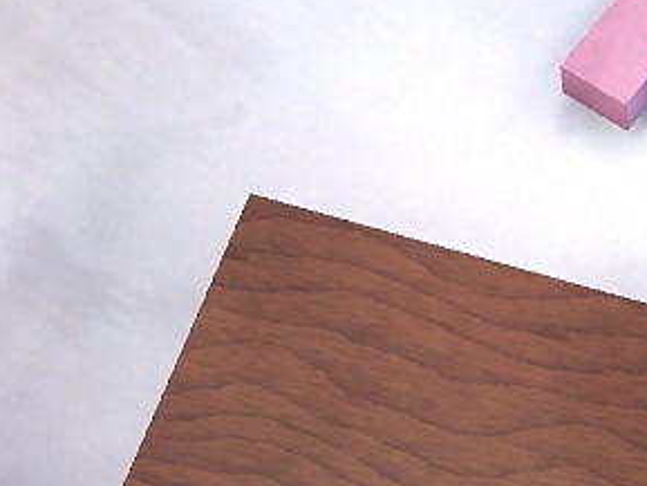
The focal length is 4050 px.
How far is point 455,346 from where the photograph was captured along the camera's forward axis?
75.8 centimetres

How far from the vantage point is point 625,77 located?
0.885m

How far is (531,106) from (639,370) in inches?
6.15

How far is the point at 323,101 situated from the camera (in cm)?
90.4

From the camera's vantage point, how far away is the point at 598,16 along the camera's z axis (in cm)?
90.8

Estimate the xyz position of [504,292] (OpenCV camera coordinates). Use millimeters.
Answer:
(34, 9, 763)

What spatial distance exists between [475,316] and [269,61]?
0.164 m

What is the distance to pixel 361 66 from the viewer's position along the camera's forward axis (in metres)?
0.907

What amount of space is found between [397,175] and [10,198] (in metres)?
0.086

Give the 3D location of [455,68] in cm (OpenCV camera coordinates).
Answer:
(3.0, -3.9, 90.5)

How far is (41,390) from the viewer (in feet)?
2.869

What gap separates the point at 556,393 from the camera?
75.1 cm

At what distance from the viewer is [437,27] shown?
0.910 m

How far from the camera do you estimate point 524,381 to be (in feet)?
2.470

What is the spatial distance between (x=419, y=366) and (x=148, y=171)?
0.158 metres

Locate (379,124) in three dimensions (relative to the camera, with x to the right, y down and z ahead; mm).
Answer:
(12, -26, 899)
